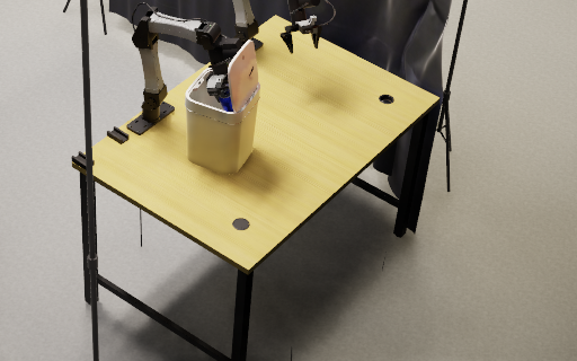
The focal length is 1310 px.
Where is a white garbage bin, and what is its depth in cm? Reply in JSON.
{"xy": [221, 131], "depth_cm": 447.5}
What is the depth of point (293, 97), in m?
4.959
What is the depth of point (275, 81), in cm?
502.2
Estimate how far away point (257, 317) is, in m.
5.116
